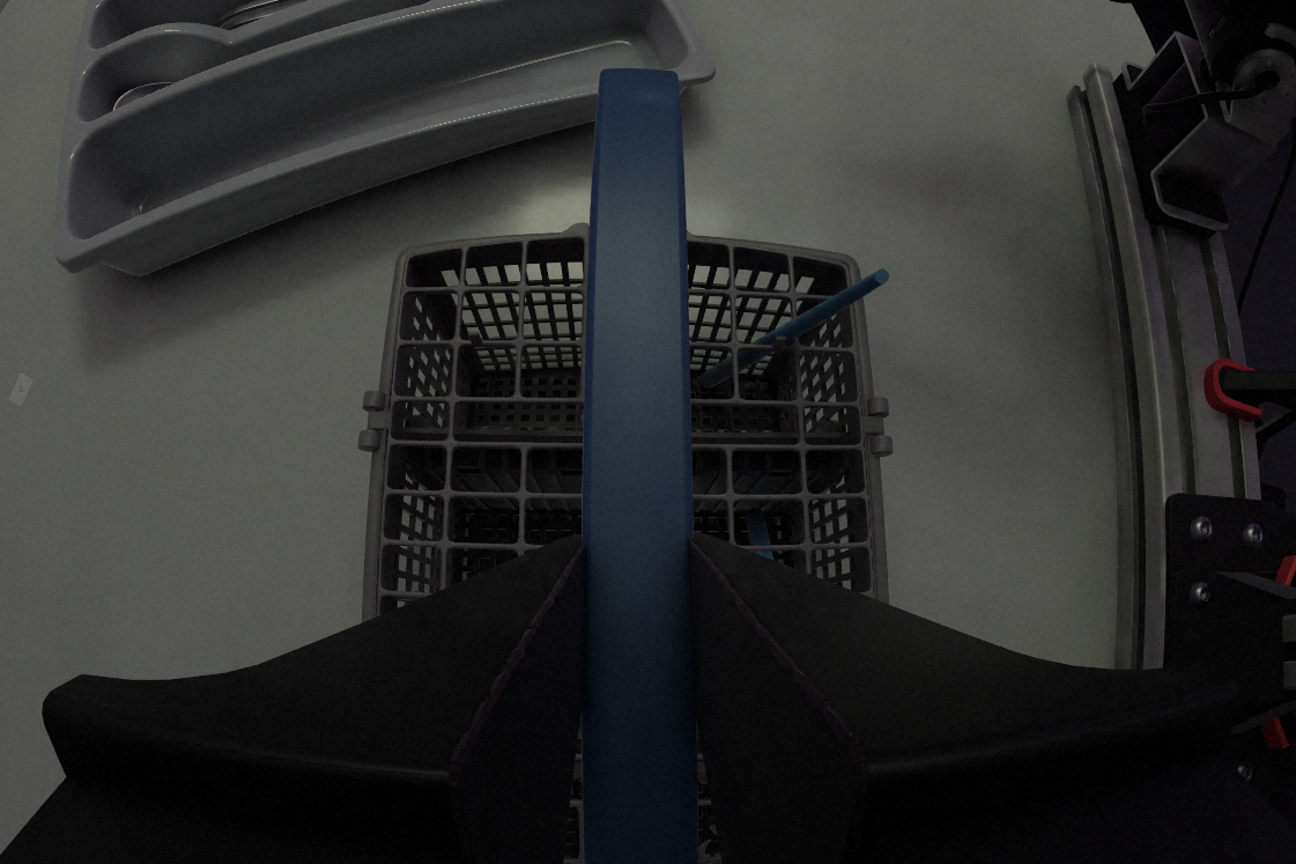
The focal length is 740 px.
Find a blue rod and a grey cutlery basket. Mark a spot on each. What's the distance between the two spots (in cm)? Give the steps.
Blue rod: at (846, 294), depth ≈ 16.8 cm
Grey cutlery basket: at (646, 762), depth ≈ 9.2 cm
Offset across the image ≈ 8.5 cm
Depth offset = 16.8 - 9.2 = 7.6 cm
Total distance = √(offset across the image² + depth offset²) = √(8.5² + 7.6²) = 11.4 cm
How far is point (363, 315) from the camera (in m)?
0.341
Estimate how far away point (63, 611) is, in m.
0.275
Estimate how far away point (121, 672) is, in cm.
27.1
